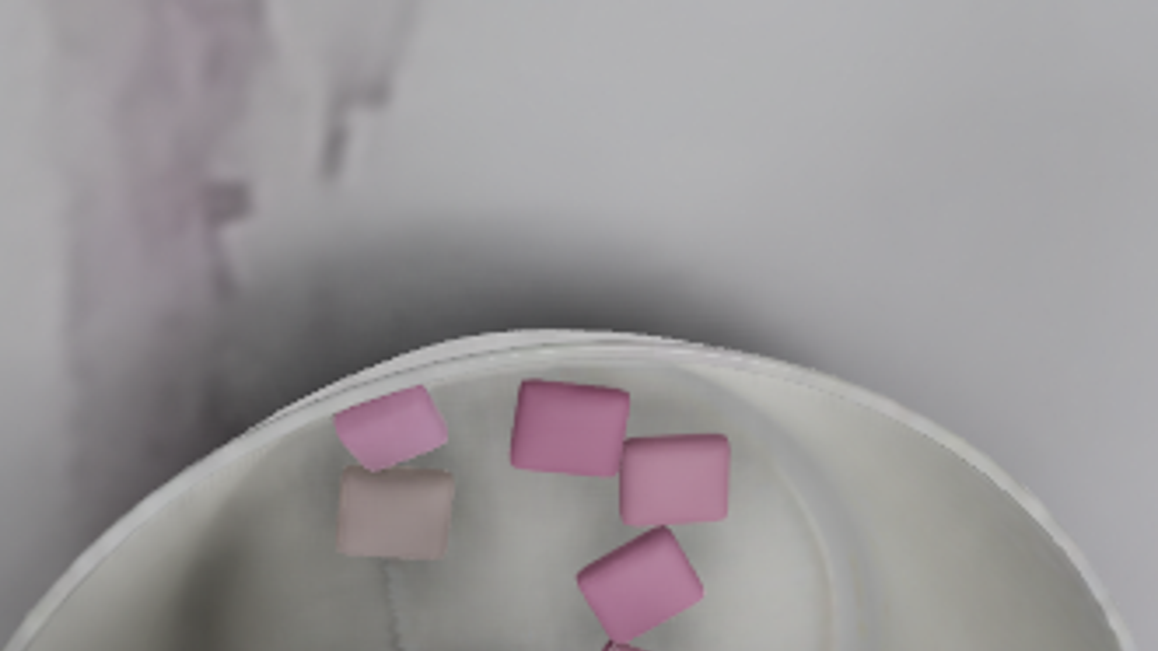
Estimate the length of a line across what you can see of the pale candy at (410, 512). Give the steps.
True size ≈ 1.4 cm
Edge pixels: (339, 508), (450, 515)
Apparent size = √((450 − 339)² + (515 − 508)²) = 111 px
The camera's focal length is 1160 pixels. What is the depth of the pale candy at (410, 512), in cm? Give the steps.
Distance = focal length × true size / apparent size = 1160 × 1.4 / 111 = 14.6 cm
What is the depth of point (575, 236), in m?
0.150
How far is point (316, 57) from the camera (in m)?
0.142
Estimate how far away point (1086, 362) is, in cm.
16.1
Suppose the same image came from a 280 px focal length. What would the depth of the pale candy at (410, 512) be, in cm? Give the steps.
Distance = focal length × true size / apparent size = 280 × 1.4 / 111 = 3.5 cm
